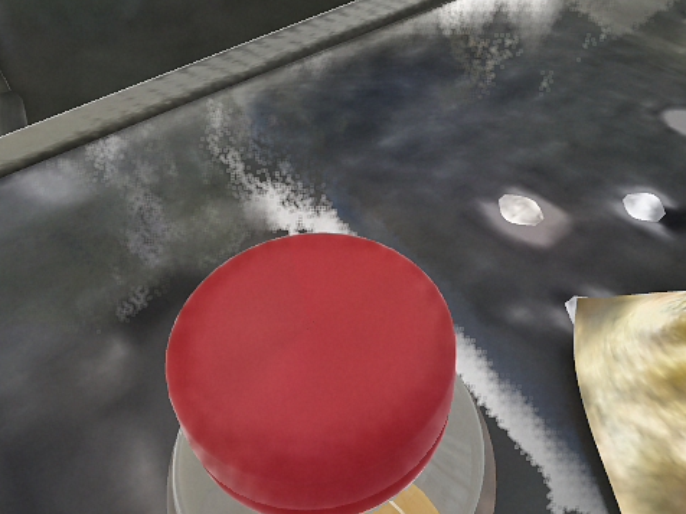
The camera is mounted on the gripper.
Query: Does the point at column 623, row 411 lie farther from the camera than the point at column 244, row 465? Write 1 for yes and 0 for no.
Result: 1
Query: Would the point at column 626, row 481 be farther from the viewpoint than the point at column 134, row 17? Write 1 for yes and 0 for no.
Result: 0
Query: Camera-to-point at column 389, row 488 range?
Result: ~2.8 in
